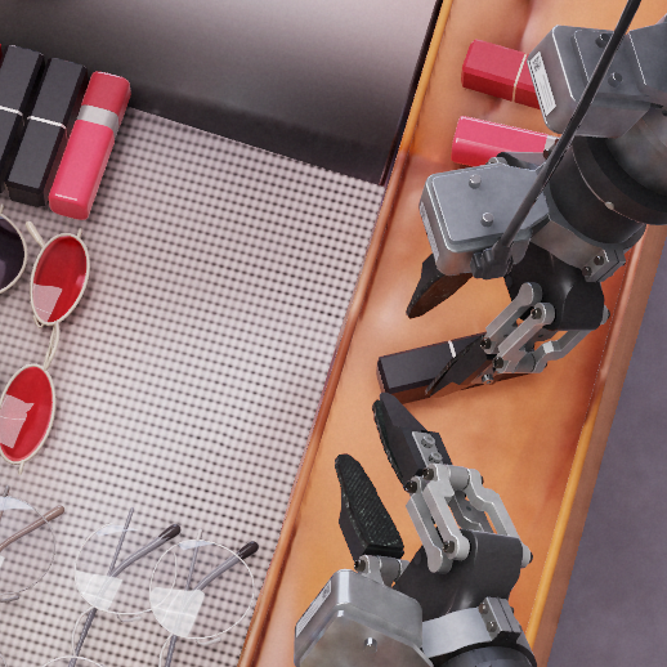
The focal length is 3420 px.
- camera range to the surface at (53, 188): 1.72 m
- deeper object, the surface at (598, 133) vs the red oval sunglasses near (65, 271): the red oval sunglasses near (65, 271)
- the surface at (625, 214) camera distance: 1.51 m
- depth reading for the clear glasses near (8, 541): 1.65 m
